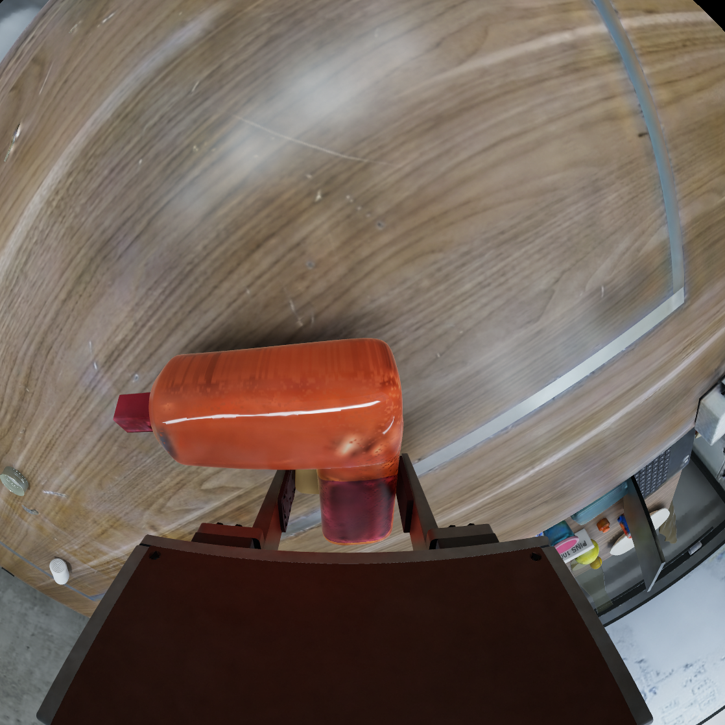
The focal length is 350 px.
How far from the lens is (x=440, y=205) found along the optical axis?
18.5 cm

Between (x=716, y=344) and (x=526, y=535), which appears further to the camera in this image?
(x=526, y=535)

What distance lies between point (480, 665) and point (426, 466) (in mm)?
238

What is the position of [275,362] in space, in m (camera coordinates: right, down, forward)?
(-0.034, 0.000, 0.135)

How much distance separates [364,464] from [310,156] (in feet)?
0.509

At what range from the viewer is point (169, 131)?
0.142 m

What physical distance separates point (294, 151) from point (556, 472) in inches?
15.14

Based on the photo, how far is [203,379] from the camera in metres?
0.128

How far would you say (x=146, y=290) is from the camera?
0.613ft

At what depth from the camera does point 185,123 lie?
0.464 ft

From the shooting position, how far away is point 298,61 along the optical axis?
0.438 ft

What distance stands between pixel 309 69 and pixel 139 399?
185 millimetres

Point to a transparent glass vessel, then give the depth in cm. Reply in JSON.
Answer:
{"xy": [587, 572], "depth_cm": 69.1}

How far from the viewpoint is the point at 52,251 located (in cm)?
15.9

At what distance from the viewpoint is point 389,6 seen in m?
0.119

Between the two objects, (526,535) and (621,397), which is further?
(526,535)

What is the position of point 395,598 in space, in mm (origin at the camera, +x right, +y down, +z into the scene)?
(10, 68, 87)

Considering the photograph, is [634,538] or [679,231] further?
[634,538]
